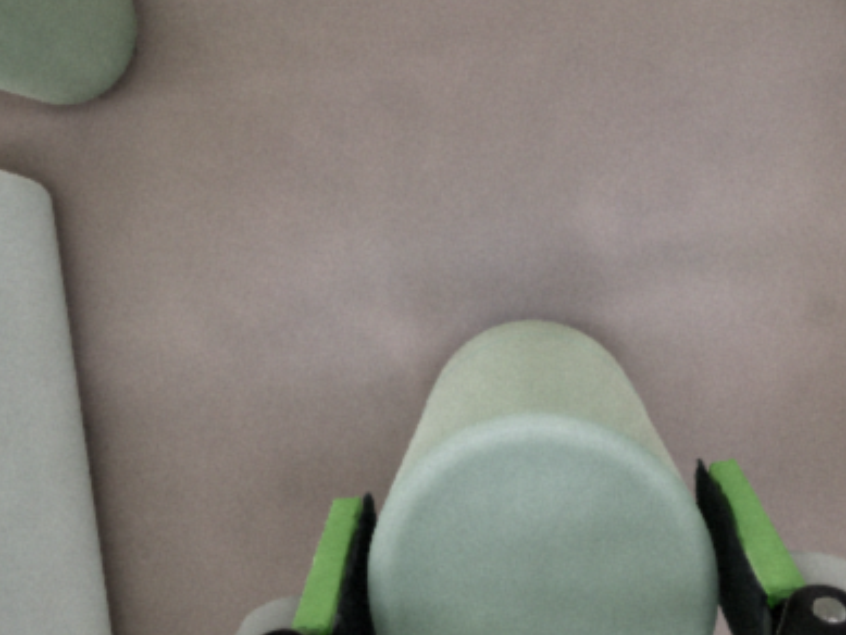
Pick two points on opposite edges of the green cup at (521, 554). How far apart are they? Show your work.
Physical size ~ 6.5 cm
Endpoints: (376, 632), (678, 470)
Apparent size = sqrt((678 - 376)**2 + (632 - 470)**2) = 343 px
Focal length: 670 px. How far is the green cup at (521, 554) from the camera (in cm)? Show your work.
Distance from the camera = focal length * physical size / apparent size = 670 * 6.5 / 343 = 12.7 cm
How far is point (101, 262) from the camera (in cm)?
30.0
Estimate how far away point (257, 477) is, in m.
0.298
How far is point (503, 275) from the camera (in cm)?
28.6
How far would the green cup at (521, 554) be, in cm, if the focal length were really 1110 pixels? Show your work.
Distance from the camera = focal length * physical size / apparent size = 1110 * 6.5 / 343 = 21.0 cm
